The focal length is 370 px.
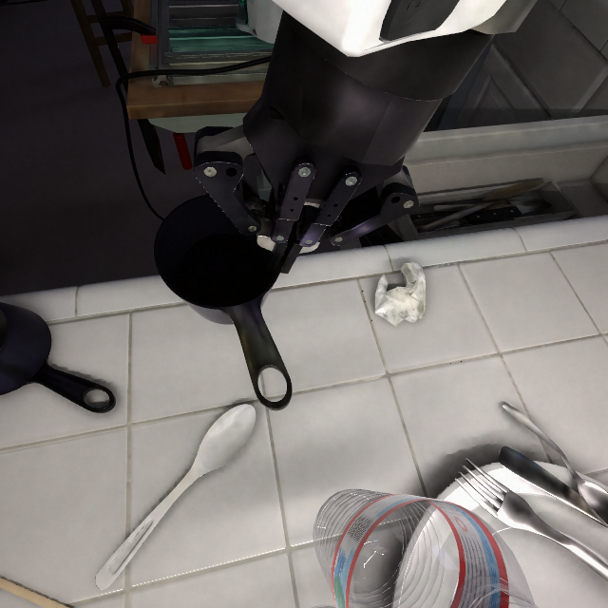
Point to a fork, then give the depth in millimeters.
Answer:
[510, 508], 269 millimeters

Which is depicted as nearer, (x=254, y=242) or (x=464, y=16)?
(x=464, y=16)

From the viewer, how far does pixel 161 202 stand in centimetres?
161.7

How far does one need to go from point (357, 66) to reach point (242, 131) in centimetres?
7.2

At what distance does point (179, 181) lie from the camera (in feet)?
5.515

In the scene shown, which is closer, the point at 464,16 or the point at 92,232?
the point at 464,16

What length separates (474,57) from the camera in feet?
0.418

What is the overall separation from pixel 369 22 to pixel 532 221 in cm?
68.7

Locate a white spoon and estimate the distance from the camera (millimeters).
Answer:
(216, 445), 296 millimeters

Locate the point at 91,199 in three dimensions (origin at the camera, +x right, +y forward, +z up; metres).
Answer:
(-0.917, 1.602, 0.449)

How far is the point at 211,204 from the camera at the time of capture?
0.934 ft

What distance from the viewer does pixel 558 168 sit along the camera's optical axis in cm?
69.4

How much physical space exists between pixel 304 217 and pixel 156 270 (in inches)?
53.44

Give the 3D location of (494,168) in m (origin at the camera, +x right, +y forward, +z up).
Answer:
(0.340, 0.662, 0.242)

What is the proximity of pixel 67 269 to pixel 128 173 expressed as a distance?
0.539m

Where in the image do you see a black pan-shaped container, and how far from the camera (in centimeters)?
(225, 271), 28.8 centimeters

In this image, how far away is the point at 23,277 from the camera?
1404 millimetres

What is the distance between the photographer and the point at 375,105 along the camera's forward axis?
0.438ft

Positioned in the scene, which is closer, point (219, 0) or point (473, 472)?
point (473, 472)

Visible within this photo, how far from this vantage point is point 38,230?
1511 millimetres
